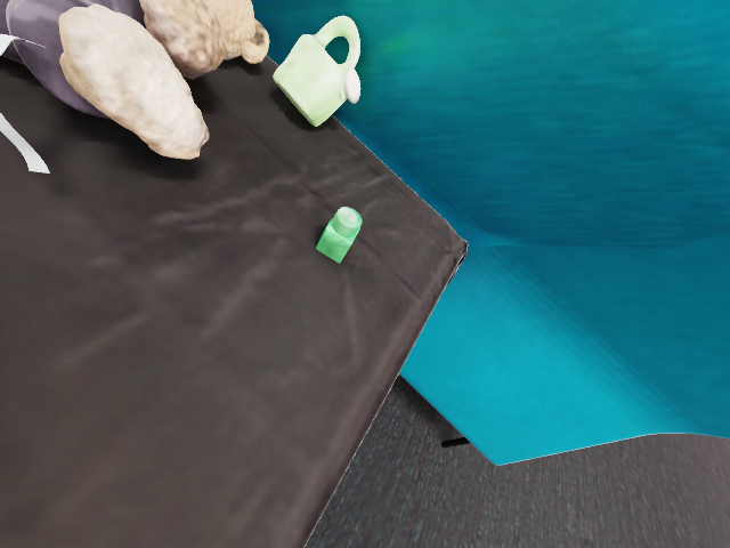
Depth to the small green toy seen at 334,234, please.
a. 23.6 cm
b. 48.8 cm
a
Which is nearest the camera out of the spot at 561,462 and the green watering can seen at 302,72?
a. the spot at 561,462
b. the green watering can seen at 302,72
b
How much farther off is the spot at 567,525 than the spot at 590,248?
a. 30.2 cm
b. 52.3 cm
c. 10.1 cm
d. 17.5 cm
b
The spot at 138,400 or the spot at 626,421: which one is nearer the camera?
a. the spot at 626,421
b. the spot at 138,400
b
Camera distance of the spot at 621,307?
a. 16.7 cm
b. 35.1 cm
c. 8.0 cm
b
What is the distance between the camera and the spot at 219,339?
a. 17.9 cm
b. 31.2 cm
a
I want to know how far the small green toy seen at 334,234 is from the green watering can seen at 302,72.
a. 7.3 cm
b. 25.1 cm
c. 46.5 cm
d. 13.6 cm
b
